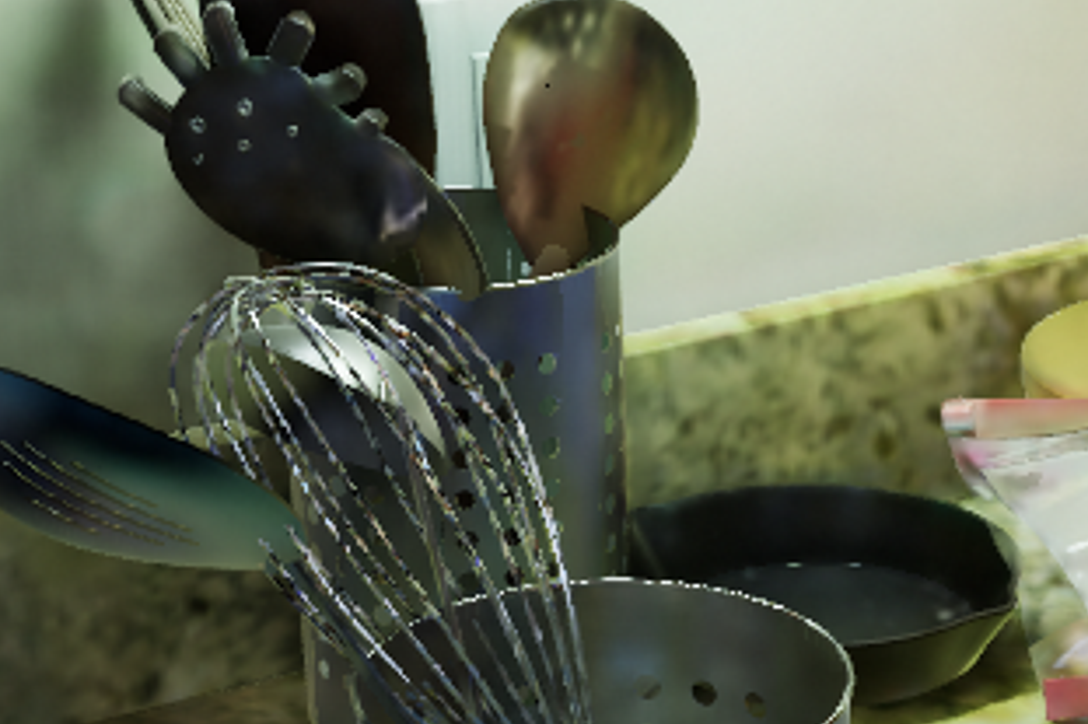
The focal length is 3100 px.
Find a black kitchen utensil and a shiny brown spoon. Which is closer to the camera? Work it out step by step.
Black kitchen utensil: pixel (302, 152), depth ≈ 96.7 cm
Shiny brown spoon: pixel (550, 92), depth ≈ 109.9 cm
Comparison: 96.7 < 109.9
Closer: black kitchen utensil
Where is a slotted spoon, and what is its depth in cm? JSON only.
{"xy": [120, 449], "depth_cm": 70.8}
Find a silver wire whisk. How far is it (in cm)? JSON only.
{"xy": [344, 302], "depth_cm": 74.0}
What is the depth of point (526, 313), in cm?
103.3
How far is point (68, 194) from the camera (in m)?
1.08
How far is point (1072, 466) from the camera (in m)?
1.17
